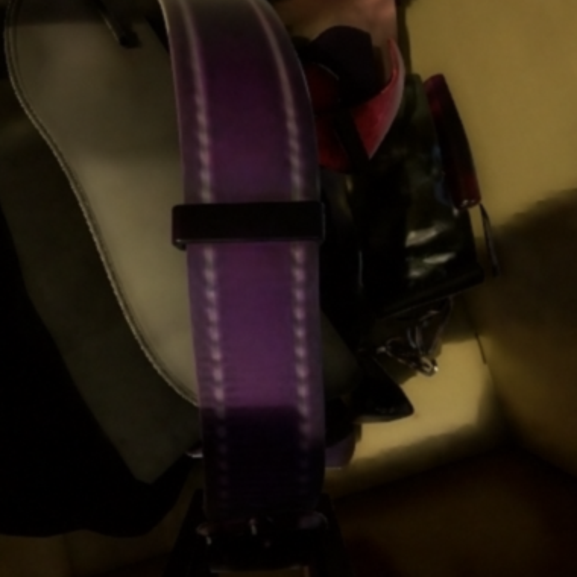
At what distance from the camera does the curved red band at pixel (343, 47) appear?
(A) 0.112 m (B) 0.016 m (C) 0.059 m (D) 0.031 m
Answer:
A
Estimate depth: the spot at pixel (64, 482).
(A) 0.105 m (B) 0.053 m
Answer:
A
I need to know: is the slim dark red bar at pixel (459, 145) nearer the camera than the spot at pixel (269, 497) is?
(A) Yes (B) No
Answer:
B
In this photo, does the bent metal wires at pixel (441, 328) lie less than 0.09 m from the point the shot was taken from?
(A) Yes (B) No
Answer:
B
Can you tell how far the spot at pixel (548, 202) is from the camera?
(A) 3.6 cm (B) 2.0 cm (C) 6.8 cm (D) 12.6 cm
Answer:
D
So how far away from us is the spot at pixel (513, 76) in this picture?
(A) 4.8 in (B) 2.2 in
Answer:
A
